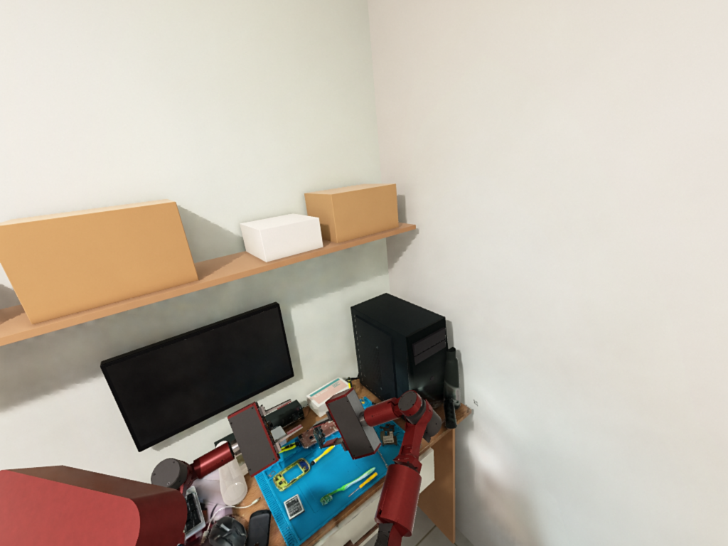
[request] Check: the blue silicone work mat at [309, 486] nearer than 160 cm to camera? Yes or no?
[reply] yes
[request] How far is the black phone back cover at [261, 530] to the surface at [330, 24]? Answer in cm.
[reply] 150.2 cm
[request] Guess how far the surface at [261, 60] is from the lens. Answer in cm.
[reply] 92.2 cm
